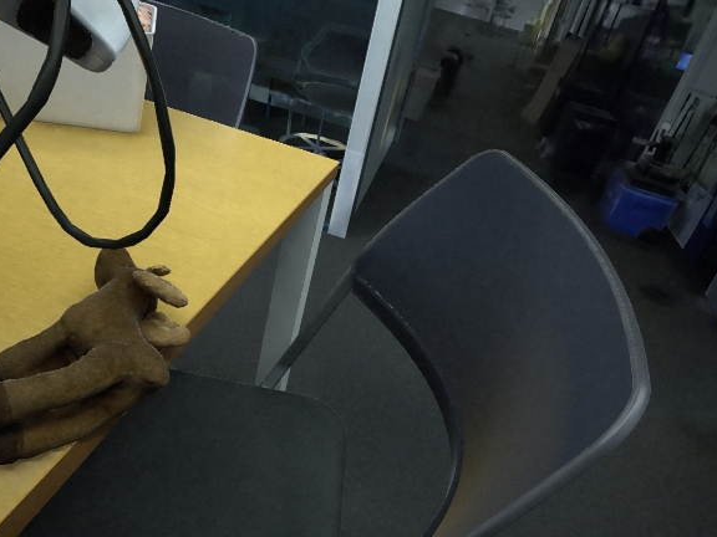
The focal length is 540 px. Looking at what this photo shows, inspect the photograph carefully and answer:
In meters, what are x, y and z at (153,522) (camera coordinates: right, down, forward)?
(-0.226, 0.282, 0.602)

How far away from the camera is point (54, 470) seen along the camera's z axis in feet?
1.24

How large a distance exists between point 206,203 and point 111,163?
6.46 inches

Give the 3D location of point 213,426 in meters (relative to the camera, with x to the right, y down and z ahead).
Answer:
(-0.195, 0.214, 0.732)

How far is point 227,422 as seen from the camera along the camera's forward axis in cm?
74.5

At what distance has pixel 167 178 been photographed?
0.675 feet

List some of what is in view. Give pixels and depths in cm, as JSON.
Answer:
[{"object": "brown moose toy", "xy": [42, 388], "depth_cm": 36.0}]

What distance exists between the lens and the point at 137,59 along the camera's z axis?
844 millimetres

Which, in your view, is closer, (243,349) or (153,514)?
(153,514)

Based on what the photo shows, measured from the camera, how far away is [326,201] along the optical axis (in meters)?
1.06

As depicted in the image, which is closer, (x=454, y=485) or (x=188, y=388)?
(x=454, y=485)

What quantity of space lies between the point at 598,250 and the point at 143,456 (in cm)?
57.1

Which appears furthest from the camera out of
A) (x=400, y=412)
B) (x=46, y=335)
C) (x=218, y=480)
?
(x=400, y=412)

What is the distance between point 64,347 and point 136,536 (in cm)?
26.9

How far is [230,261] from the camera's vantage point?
64.7 cm

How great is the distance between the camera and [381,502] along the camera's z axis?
5.137 ft

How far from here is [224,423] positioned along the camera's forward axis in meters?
0.74

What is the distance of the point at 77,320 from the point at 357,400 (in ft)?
5.08
